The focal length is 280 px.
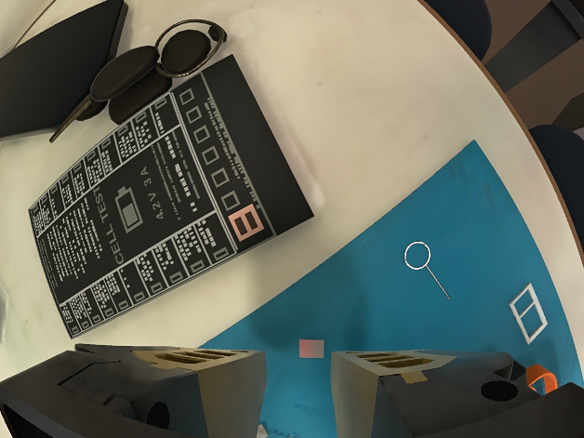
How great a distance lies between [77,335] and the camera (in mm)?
111

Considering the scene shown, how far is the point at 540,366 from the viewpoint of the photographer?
86mm

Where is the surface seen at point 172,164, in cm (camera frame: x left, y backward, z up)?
(4.8, -10.5, 2.1)

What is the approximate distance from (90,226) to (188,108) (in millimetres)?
71

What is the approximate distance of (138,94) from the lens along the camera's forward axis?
106 mm

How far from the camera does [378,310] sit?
104 mm

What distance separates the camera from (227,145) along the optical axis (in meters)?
0.10

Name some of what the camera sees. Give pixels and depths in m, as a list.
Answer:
- black rectangular board (114, 204): 0.108 m

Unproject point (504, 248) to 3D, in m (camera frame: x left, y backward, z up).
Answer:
(-0.092, -0.098, -0.015)

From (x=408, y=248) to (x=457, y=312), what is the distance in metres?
0.04

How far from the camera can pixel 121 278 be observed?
10.7cm

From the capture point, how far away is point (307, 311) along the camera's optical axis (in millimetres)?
106

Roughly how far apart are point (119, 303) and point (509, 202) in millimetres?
178

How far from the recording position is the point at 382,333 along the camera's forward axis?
0.10 meters

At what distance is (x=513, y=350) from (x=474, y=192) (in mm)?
82
